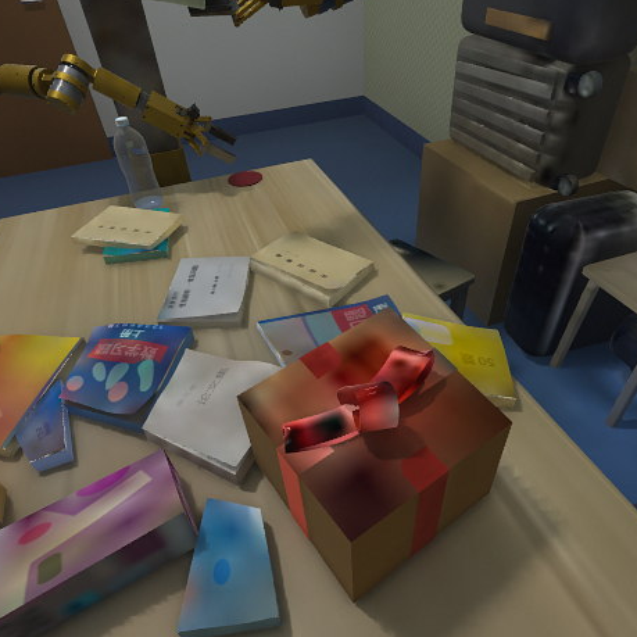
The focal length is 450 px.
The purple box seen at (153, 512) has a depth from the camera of 44.1 centimetres.
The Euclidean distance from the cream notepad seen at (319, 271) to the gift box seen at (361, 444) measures 44.2 centimetres.
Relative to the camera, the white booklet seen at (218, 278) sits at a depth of 81.6 centimetres.
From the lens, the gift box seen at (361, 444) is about 40.8 centimetres away.
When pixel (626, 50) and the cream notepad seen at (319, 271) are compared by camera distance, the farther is pixel (626, 50).
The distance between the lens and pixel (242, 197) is 110.5 centimetres.
